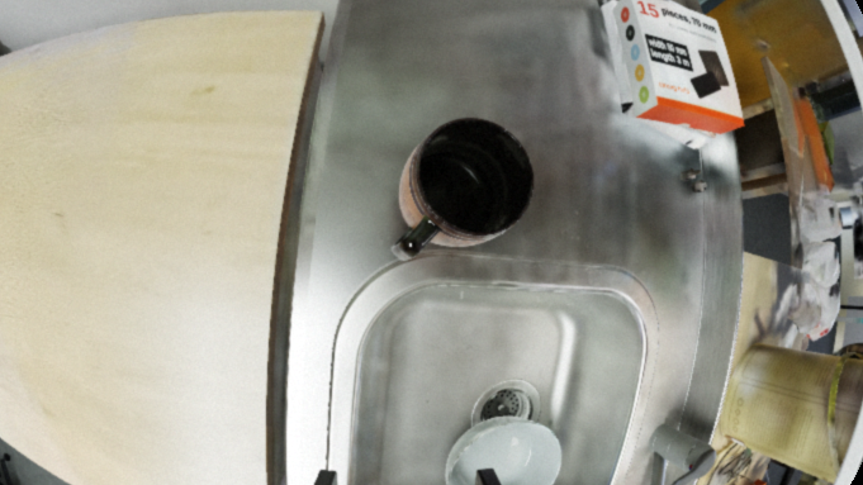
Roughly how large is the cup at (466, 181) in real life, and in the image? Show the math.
True size: about 10.2 cm
Edge pixels: (399, 197), (531, 167)
Size in the image = sqrt((531 - 399)^2 + (197 - 167)^2) = 135 px
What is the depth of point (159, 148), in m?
0.311
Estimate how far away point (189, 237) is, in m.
0.310
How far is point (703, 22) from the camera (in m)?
0.287
